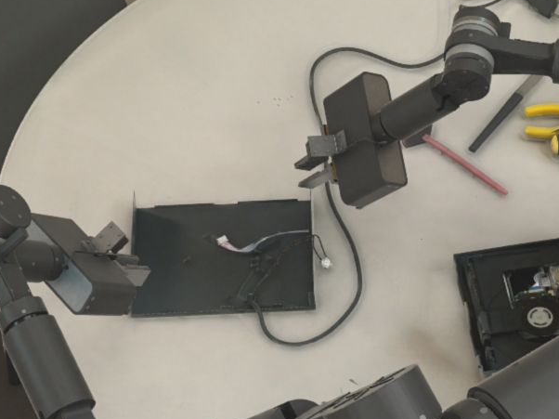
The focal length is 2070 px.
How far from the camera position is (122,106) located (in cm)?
277.5

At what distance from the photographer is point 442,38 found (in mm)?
2818

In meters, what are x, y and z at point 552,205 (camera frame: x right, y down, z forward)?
(0.345, -0.005, 2.621)

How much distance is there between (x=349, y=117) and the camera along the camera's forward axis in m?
2.488

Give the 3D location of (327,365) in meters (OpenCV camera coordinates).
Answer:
(0.057, 0.187, 2.487)

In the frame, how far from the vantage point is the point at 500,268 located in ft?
8.324

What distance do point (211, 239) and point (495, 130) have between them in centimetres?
40.4

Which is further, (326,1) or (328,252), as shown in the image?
(326,1)

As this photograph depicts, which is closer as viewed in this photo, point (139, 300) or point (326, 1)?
point (139, 300)

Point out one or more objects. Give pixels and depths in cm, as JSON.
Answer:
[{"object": "black handled knife", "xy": [489, 129], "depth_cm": 269.7}, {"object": "black power cord", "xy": [353, 247], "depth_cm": 259.2}]

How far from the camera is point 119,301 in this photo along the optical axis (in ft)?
7.602

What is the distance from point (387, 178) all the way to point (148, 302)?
34.8 cm

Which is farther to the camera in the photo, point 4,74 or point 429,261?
point 4,74

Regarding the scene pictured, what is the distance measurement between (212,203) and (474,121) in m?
0.365

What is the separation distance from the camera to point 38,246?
2.275 m

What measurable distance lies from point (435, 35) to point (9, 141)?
2.254ft

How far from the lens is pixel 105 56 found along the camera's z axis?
2.837m

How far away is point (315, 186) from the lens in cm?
256.9
